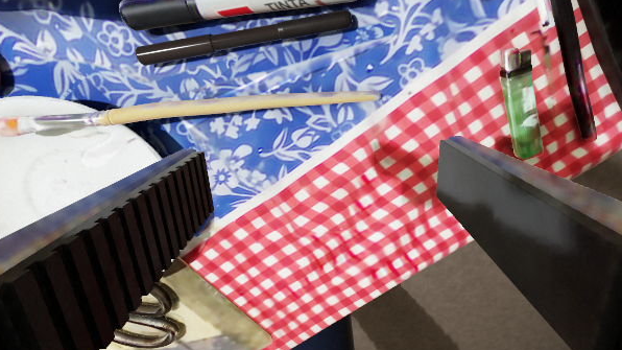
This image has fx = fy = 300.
Seen from the camera, the black scissors at [153, 311] lies at a depth of 282 mm.
The paintbrush at [15, 124] sits 196 mm from the camera.
The vector from the green lighter at [511, 71] to the black pen at [565, 28] has a length of 43 mm.
